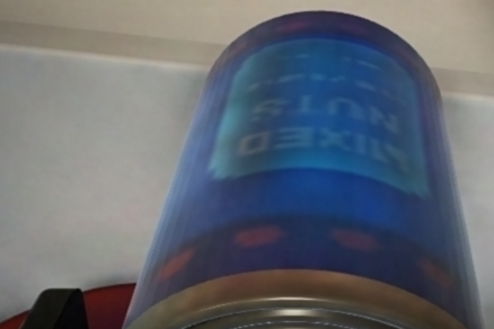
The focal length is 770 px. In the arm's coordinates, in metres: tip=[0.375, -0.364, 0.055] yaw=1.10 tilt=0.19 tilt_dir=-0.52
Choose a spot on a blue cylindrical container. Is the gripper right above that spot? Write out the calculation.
Blue cylindrical container: pixel (314, 127)
Going straight down, the gripper lands at: (319, 107)
Error right in the picture ≈ 0.001 m
Error up in the picture ≈ 0.030 m (as if seen from straight overhead; perspective puts the point's pixel below the landing spot)
Picture right, in the arm's axes = (cos(yaw), sin(yaw)) = (cos(1.10), sin(1.10)) = (0.454, 0.891)
Picture up, in the arm's axes = (-sin(yaw), cos(yaw)) = (-0.891, 0.454)
Move = error right × picture right + error up × picture up = 0.001 × (0.454, 0.891) + 0.030 × (-0.891, 0.454) = (-0.026, 0.015) m
Target = tip + move = (0.375, -0.364) + (-0.026, 0.015) = (0.349, -0.349) m
Length of the move = √((-0.026)² + 0.015²) = 0.030 m
Lined up (within 0.02 m)? 0.030 ≥ 0.02, so no
